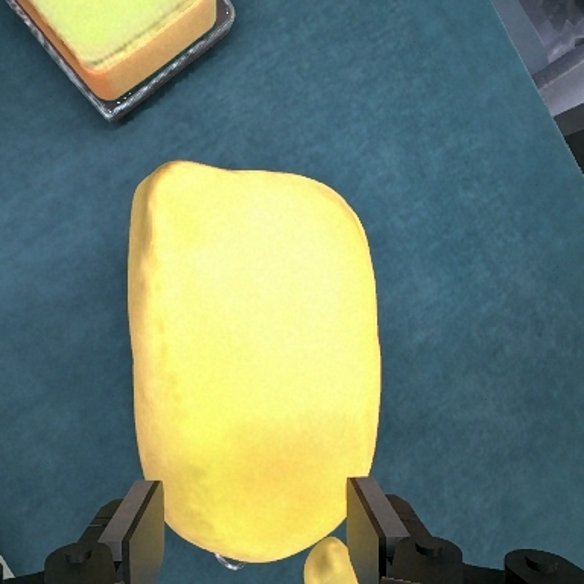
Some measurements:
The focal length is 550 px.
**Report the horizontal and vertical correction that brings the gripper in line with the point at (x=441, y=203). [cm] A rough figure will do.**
10 cm right, then 10 cm up.

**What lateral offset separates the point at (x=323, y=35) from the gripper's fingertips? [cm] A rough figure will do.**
4 cm right.

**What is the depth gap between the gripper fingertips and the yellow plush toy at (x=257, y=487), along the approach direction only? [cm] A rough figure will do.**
4 cm.

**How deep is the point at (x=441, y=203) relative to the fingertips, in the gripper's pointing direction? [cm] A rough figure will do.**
15 cm.

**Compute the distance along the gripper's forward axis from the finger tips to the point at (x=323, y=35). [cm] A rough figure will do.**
15 cm.

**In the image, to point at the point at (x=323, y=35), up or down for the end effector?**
Up.

